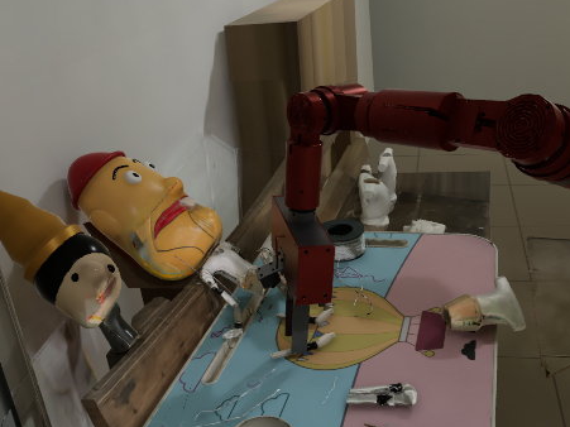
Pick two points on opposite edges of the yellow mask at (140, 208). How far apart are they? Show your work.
Physical size ~ 13.2 cm
Endpoints: (113, 242), (168, 177)
Size in pixels = sqrt((168 - 113)**2 + (242 - 177)**2) = 85 px
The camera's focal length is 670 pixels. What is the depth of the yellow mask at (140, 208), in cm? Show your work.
Distance = focal length * physical size / size in pixels = 670 * 13.2 / 85 = 104.0 cm
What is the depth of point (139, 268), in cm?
103.9
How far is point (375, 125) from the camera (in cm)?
70.4
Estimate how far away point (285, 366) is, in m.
0.868
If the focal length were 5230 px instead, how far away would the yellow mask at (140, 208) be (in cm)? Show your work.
Distance = focal length * physical size / size in pixels = 5230 * 13.2 / 85 = 812.2 cm
